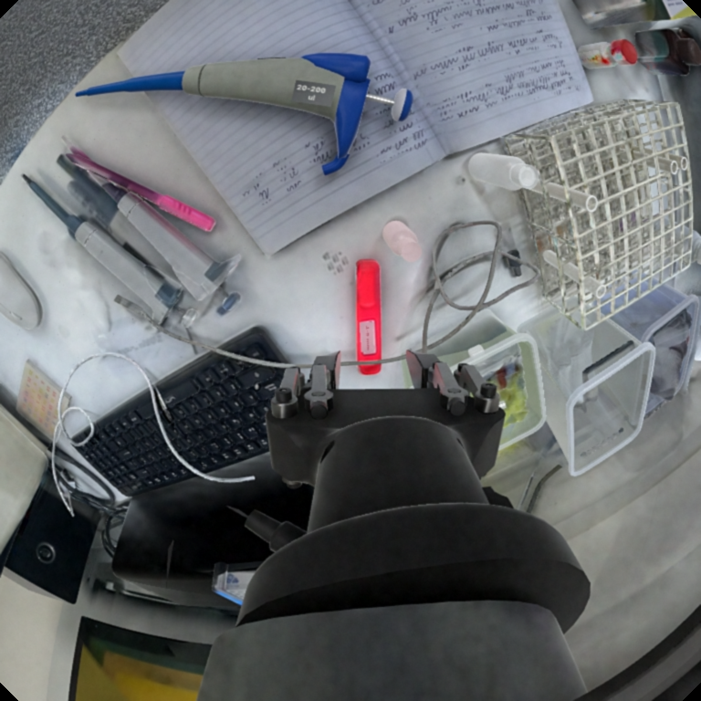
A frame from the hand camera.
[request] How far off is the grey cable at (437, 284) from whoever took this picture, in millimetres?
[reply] 261 mm
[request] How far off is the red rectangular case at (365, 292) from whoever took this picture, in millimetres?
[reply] 269 mm
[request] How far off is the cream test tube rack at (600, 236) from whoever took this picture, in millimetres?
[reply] 262 mm
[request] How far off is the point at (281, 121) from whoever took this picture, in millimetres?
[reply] 185 mm
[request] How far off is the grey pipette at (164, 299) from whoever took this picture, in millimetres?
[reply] 248 mm
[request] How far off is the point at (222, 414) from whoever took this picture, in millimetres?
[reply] 318 mm
